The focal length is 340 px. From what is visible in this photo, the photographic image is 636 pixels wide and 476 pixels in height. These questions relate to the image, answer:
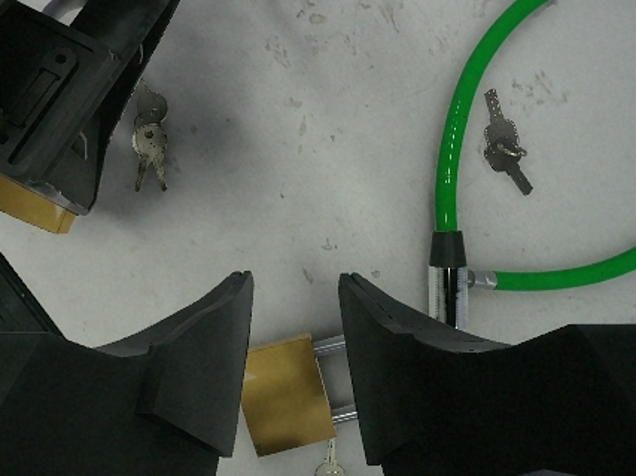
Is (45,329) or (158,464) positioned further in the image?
(45,329)

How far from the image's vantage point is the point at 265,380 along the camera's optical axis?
0.211 meters

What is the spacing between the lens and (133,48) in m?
0.113

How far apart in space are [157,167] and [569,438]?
230mm

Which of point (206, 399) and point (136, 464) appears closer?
point (136, 464)

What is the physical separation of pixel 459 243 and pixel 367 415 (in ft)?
0.453

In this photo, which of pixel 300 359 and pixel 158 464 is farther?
pixel 300 359

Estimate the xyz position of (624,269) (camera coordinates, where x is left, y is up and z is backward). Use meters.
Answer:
(-0.193, -0.020, -0.231)

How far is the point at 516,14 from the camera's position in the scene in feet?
0.716

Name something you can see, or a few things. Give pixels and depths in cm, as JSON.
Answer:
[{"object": "silver keys", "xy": [146, 148], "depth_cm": 21.2}, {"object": "brass padlock", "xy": [268, 393], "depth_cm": 21.1}, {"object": "green cable lock", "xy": [444, 298], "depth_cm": 21.4}]

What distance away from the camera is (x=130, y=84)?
0.135m

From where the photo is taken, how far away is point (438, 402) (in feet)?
0.224

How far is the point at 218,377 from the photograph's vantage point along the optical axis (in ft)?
0.292

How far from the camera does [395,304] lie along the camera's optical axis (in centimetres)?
10.5

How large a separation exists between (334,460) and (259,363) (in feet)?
0.291

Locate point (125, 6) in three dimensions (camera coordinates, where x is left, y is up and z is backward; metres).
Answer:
(0.067, 0.081, -0.114)

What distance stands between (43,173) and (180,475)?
0.312ft

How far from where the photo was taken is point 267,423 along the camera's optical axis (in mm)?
212
